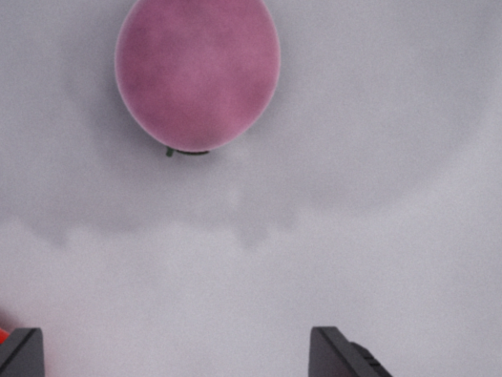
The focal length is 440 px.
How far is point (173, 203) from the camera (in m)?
0.218
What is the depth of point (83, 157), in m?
0.211
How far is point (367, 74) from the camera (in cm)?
20.4
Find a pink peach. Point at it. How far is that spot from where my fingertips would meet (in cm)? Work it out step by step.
Where the fingertips would meet: pixel (178, 346), depth ≈ 14.8 cm
Pink peach: pixel (196, 28), depth ≈ 14.2 cm
Ahead = object depth − fingertip depth = 14.2 − 14.8 = -0.6 cm
Right of the fingertips ≈ 0.6 cm
Down from the fingertips ≈ -10.3 cm
Straight-line distance = √(ahead² + right² + down²) = √((-0.6)² + 0.6² + (-10.3)²) = 10.3 cm
